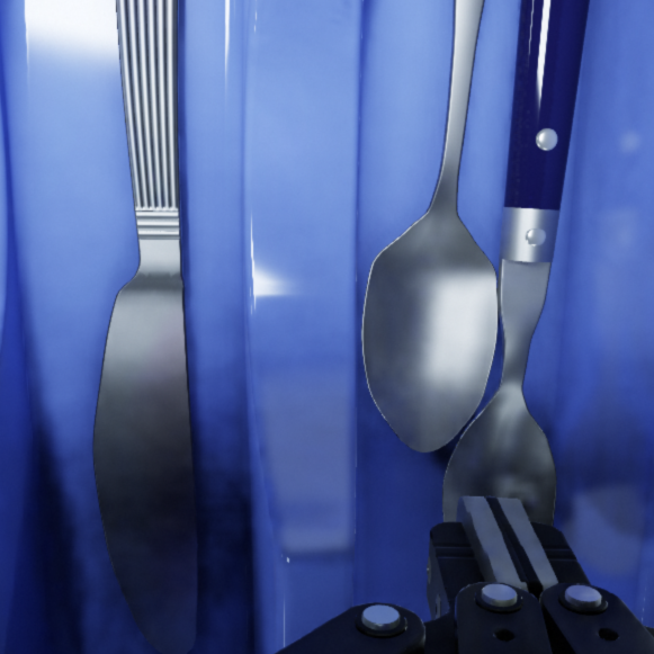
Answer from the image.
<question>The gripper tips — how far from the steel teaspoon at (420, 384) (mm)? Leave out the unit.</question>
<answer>35</answer>
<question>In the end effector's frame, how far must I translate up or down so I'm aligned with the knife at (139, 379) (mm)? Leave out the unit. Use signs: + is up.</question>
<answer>+30</answer>
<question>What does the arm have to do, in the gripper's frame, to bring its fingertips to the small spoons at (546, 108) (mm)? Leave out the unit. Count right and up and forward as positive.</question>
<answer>[+11, +83, +17]</answer>
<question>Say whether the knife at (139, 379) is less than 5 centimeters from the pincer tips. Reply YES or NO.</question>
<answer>NO</answer>
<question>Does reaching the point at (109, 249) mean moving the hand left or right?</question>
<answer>left</answer>
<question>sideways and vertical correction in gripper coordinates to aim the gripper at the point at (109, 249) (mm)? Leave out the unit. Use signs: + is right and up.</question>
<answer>[-75, +56]</answer>
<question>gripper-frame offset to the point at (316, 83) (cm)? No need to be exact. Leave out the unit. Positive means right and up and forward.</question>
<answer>[-3, +9, +2]</answer>
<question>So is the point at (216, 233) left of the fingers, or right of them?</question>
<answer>left</answer>
